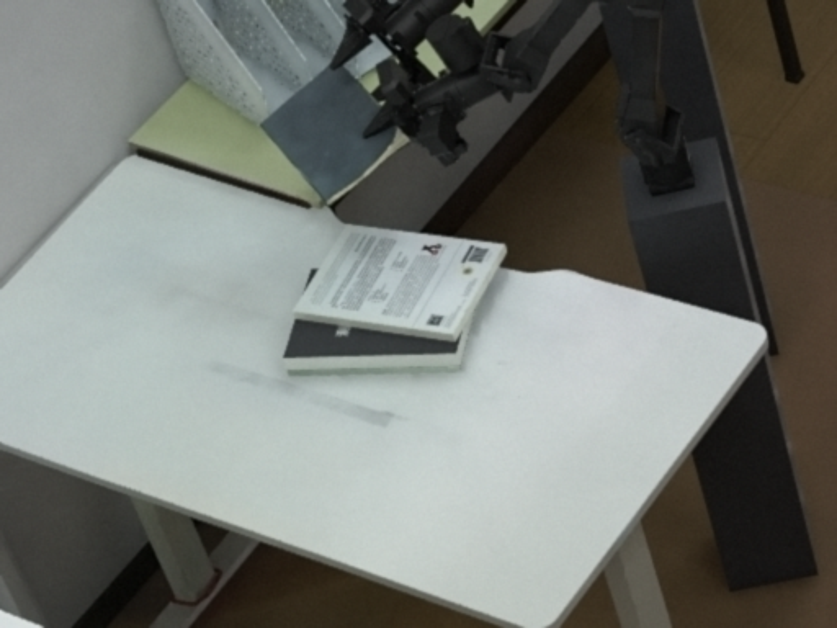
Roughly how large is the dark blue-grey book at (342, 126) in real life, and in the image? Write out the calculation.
Physical size ≈ 15.0 cm
Opposite edges: (294, 168), (375, 99)
Size in the image = √((375 − 294)² + (168 − 99)²) = 106 px
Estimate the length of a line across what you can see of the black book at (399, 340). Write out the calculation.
Physical size ≈ 26.1 cm
Opposite edges: (286, 348), (467, 336)
Size in the image = √((467 − 286)² + (348 − 336)²) = 181 px
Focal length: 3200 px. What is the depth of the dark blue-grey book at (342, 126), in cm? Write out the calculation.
Depth = focal length × physical size / size in the image = 3200 × 15.0 / 106 = 452.8 cm
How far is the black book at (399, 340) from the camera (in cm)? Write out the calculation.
Depth = focal length × physical size / size in the image = 3200 × 26.1 / 181 = 461.4 cm
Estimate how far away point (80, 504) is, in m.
5.148
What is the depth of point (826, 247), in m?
5.491
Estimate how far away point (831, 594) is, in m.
4.926
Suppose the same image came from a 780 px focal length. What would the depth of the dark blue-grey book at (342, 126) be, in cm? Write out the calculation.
Depth = focal length × physical size / size in the image = 780 × 15.0 / 106 = 110.4 cm
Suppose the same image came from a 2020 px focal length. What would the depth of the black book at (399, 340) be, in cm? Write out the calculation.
Depth = focal length × physical size / size in the image = 2020 × 26.1 / 181 = 291.3 cm
